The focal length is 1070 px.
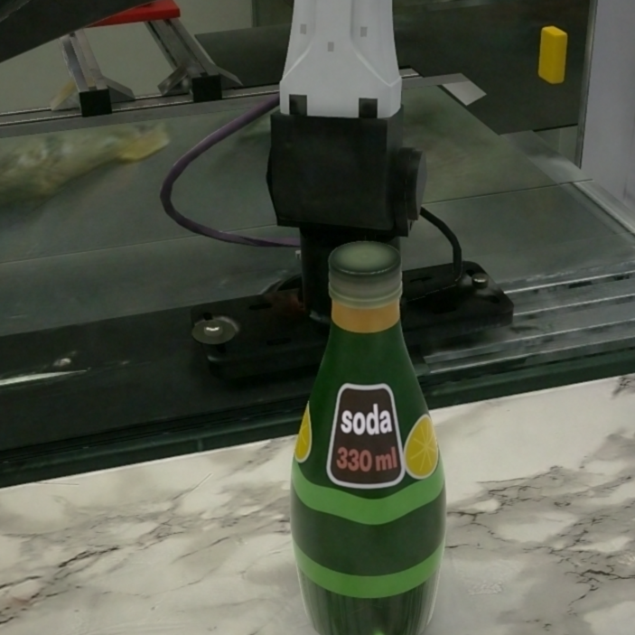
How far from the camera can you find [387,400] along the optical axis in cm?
41.9

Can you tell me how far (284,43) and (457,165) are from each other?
42.1cm

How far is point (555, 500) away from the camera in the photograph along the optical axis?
56.4 centimetres

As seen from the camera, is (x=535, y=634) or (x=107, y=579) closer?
(x=535, y=634)

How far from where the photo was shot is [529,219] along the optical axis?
855 mm

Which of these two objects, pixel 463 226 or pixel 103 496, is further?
pixel 463 226

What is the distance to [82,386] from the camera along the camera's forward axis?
66.6cm

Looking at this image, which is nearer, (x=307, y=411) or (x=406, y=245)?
(x=307, y=411)

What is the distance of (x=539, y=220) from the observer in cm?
85.3

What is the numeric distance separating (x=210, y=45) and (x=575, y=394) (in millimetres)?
800

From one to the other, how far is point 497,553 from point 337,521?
0.131 m

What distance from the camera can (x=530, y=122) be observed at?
103.8 cm

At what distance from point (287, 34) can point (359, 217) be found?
30.61 inches

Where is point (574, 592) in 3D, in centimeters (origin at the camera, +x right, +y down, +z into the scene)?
(12.2, 13.0, 50.8)

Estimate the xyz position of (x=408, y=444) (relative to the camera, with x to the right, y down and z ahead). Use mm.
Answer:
(36, 51, 428)

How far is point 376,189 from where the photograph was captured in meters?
0.589

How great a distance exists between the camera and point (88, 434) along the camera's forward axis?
62.6 cm
